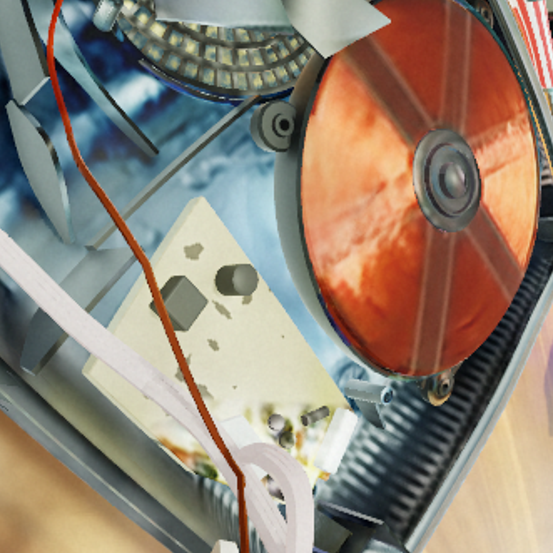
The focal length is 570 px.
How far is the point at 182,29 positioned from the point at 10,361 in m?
0.12

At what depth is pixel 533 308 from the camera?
275mm

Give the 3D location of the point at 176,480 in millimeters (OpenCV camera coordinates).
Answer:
(-31, 62, 164)

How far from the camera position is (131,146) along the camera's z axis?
0.16m

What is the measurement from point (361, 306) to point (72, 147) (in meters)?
0.12

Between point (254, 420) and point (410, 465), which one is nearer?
point (254, 420)

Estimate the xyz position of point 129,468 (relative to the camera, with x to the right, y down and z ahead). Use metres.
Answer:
(-0.038, 0.049, 0.137)

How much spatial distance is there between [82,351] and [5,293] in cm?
2.9

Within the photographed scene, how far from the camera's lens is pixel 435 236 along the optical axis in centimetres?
21.2

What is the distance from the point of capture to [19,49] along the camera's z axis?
0.12 m

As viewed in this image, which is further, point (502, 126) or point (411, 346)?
point (502, 126)

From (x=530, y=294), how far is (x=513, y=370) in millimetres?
49

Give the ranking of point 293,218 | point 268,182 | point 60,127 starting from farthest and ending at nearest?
point 268,182, point 293,218, point 60,127

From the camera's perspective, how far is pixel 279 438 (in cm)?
18.8

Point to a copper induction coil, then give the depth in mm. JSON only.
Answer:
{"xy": [440, 256], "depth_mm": 214}

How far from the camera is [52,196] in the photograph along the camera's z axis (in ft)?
0.45

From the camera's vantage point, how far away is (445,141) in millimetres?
207

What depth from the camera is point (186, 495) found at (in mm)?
164
